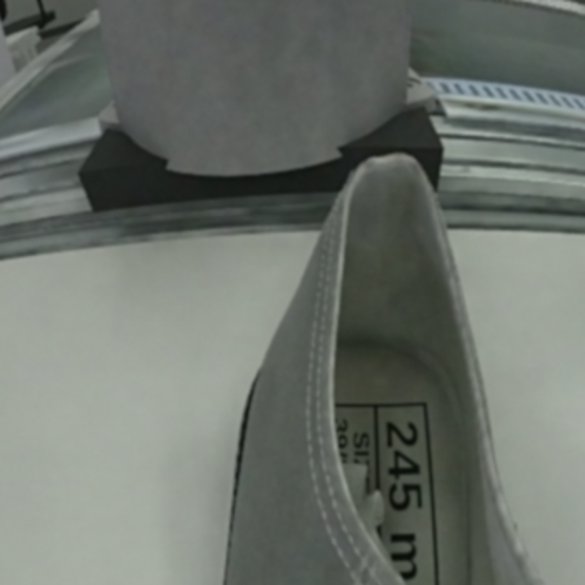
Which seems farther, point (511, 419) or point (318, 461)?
point (511, 419)

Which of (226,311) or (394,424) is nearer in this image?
(394,424)

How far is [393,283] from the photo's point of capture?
122mm

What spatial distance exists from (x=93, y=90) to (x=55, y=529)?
13.46 inches

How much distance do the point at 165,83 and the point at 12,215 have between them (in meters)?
0.14

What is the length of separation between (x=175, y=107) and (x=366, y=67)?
84 millimetres

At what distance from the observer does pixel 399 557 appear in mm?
99

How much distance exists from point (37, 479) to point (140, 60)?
17.3cm

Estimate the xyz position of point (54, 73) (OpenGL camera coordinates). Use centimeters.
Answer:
(-24.4, 22.7, -40.6)

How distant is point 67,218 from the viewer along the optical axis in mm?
261

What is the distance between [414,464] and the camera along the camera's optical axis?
0.375 ft

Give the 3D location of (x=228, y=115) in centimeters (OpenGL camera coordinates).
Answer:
(-2.7, 7.3, -18.3)

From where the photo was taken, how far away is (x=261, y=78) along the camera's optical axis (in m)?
0.17

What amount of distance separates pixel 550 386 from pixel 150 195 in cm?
19.2

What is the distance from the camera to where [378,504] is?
0.10 meters

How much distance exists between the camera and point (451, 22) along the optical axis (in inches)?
17.00

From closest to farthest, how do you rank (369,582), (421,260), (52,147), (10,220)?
(369,582) → (421,260) → (10,220) → (52,147)

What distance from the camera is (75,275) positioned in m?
0.20

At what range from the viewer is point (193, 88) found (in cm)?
17.9

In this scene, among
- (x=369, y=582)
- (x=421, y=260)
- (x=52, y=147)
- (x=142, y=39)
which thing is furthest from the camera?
(x=52, y=147)

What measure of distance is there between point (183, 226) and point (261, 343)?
0.343 feet

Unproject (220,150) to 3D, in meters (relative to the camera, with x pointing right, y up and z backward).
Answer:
(-0.031, 0.060, -0.192)
